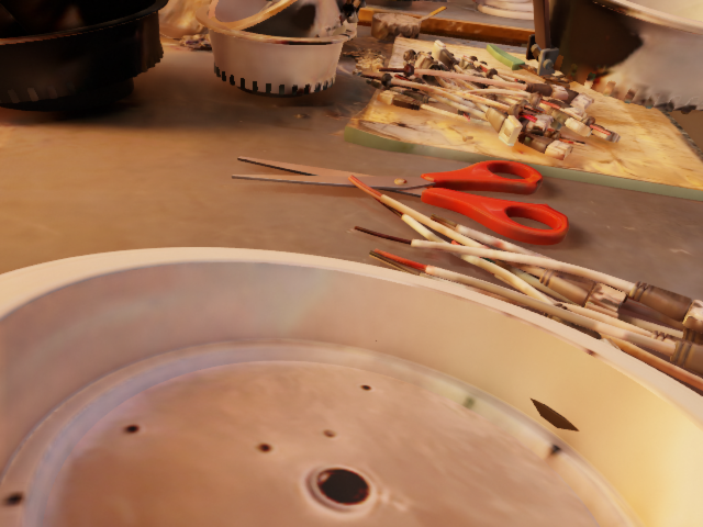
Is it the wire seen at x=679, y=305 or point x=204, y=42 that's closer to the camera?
The wire seen at x=679, y=305

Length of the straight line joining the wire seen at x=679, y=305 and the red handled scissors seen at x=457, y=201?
11.4 centimetres

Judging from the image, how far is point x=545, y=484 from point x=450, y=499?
2.5 centimetres

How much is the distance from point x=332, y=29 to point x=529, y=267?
24.8 centimetres

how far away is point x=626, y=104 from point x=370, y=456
46.2 centimetres

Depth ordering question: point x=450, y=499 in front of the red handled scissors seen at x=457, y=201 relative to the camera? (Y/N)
Y

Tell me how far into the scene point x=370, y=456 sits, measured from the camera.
10.8 centimetres

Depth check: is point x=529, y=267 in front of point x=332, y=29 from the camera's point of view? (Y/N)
Y

